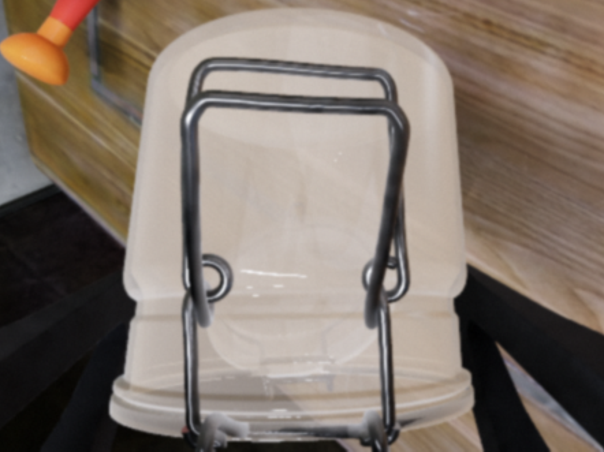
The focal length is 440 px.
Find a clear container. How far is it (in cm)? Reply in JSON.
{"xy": [339, 116], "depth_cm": 7.9}
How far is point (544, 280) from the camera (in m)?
0.310
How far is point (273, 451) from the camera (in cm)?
52.9
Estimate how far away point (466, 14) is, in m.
0.276
